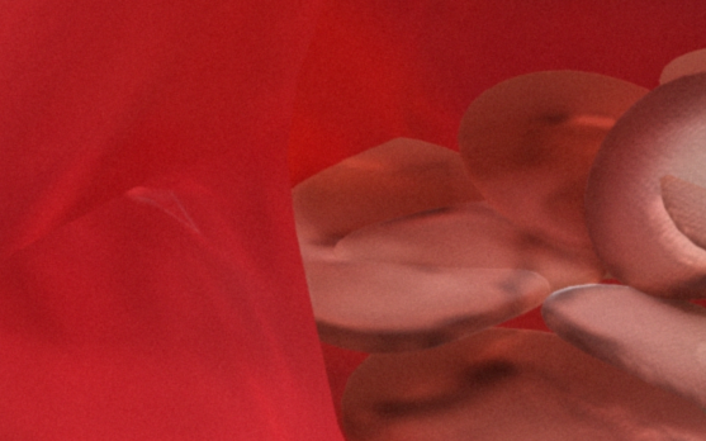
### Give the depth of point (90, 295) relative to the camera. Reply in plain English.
Depth: 3.6 in.

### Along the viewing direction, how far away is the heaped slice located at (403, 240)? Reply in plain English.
Estimated at 9.0 in.

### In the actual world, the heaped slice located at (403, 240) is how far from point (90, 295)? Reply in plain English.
roughly 5.5 in

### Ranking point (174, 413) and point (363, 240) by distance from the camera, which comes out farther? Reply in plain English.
Point (363, 240) is the farther one.

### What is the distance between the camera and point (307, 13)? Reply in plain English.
3.8 in.

